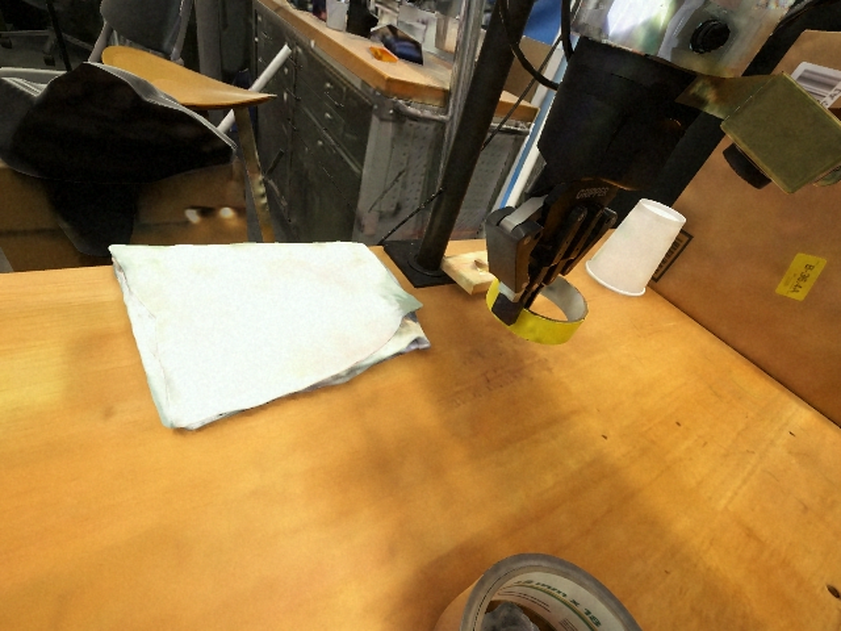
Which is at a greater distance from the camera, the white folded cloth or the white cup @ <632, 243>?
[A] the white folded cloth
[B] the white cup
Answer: [B]
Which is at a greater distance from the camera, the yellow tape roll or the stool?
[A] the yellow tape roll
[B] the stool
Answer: [B]
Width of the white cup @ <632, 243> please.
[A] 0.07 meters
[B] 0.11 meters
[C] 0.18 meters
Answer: [A]
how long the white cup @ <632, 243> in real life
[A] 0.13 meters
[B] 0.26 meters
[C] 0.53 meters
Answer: [A]
